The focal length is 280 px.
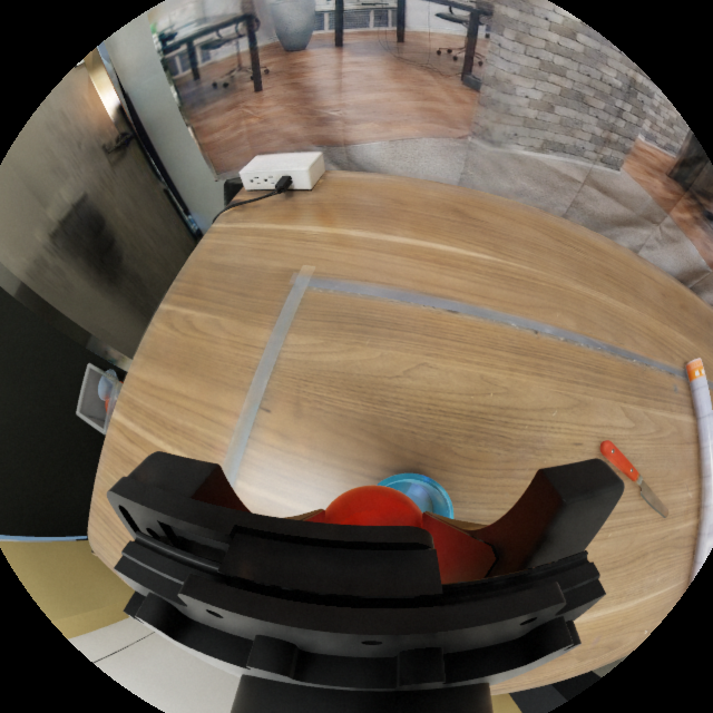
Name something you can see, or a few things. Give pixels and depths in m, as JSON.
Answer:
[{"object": "white box", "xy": [290, 165], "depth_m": 0.382}, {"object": "knife", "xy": [607, 446], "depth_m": 0.215}]

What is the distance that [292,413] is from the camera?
0.885 ft

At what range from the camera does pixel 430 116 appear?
337mm

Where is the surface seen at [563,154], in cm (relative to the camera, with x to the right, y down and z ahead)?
(35.6, -34.8, 29.4)

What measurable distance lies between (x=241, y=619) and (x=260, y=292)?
348 millimetres

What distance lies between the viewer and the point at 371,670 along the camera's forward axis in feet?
0.069

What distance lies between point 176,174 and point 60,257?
0.818 metres

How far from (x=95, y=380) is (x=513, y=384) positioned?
1692 millimetres

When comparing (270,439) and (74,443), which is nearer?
(270,439)

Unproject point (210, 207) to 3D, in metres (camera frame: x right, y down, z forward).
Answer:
(-0.917, -0.931, 1.406)

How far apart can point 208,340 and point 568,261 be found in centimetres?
53.2

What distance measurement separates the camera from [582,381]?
260 millimetres

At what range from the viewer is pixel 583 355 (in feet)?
0.892

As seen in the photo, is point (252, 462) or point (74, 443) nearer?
point (252, 462)

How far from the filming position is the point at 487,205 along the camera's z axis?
383 mm

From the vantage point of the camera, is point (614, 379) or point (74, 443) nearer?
point (614, 379)

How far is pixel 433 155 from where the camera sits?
401 mm

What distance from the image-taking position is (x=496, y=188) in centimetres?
41.7
